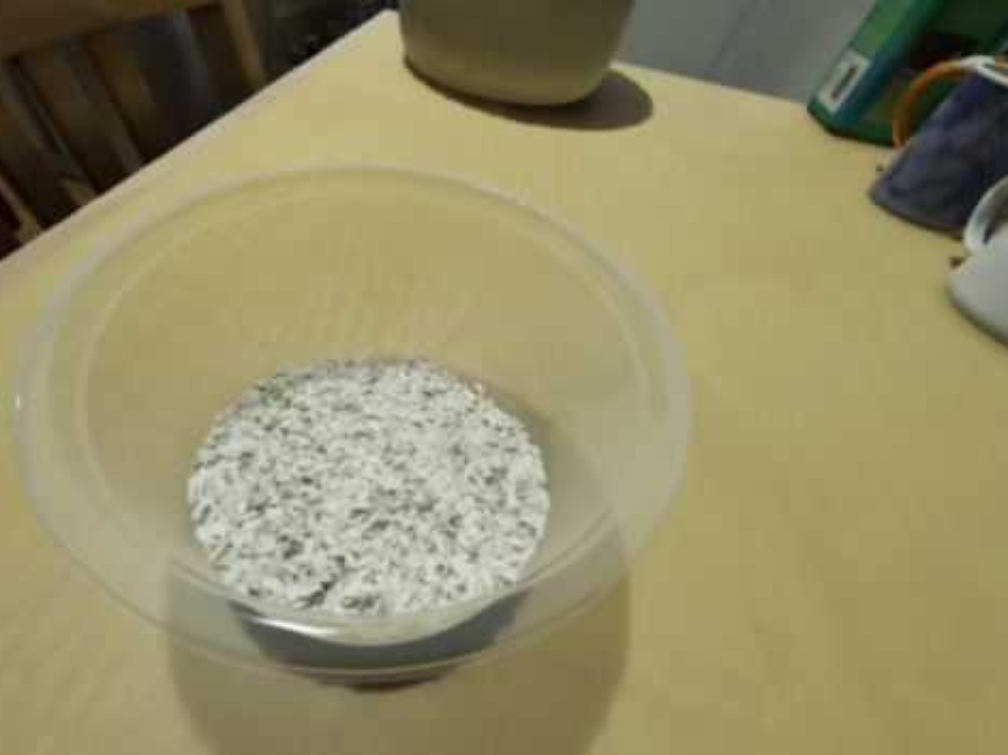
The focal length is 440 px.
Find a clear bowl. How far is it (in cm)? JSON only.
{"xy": [178, 283], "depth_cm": 11.9}
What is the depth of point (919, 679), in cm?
13.8
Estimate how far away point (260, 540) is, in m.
0.116
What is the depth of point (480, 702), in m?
0.119
